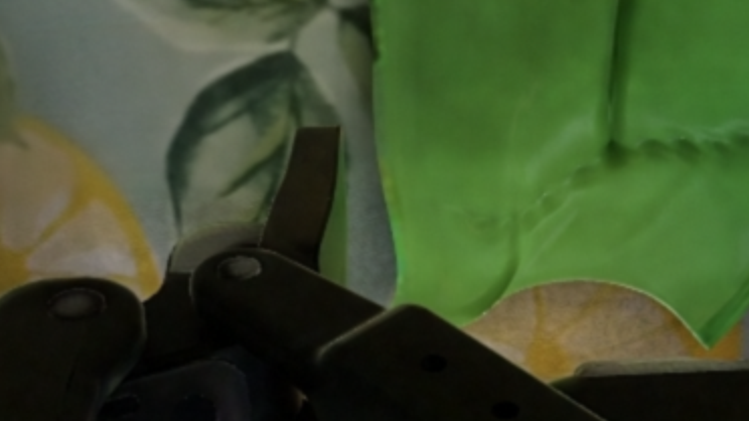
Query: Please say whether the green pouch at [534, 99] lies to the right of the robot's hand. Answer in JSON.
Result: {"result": false}
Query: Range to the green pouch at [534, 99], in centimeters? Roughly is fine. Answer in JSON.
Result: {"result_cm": 18}
